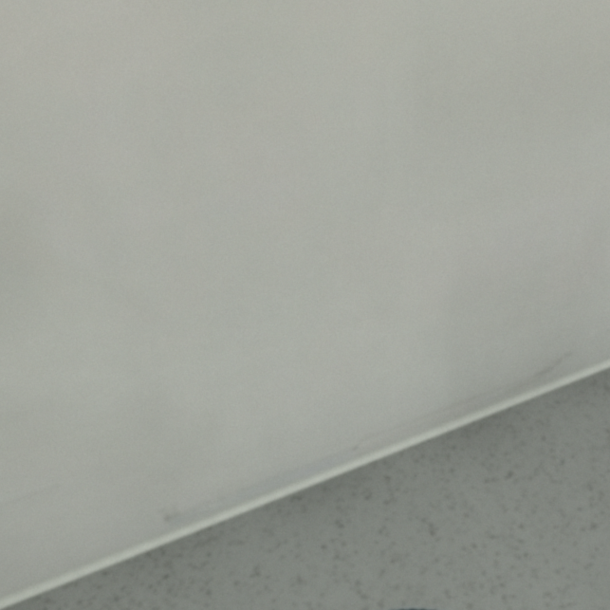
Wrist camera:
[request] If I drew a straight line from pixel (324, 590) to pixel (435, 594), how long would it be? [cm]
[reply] 6.1 cm.
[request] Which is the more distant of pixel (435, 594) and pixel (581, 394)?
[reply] Pixel (581, 394).
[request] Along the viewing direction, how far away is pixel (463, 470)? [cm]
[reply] 45.4 cm.
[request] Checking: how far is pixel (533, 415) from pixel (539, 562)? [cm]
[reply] 11.9 cm.
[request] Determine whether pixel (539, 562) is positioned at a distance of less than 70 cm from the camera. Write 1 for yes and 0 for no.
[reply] 1
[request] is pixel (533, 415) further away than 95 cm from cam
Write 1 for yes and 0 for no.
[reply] 0
